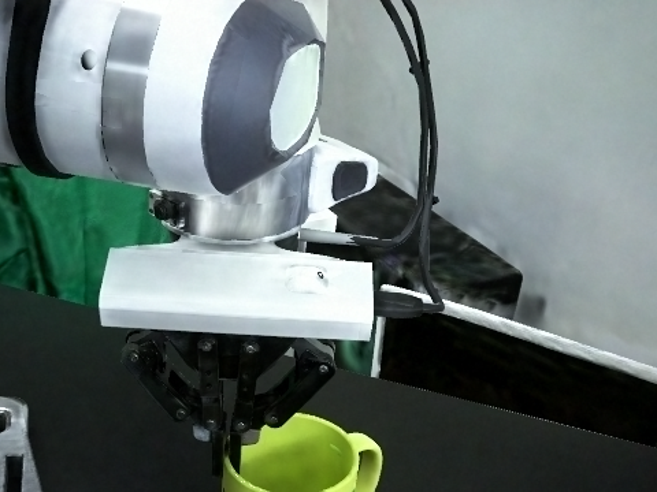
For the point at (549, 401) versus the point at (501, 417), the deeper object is the point at (549, 401).
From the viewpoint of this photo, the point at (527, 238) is 1.906 m away.
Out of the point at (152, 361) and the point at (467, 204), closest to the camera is the point at (152, 361).
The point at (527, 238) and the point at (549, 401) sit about 0.515 m from each other.
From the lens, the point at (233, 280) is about 0.519 m away.
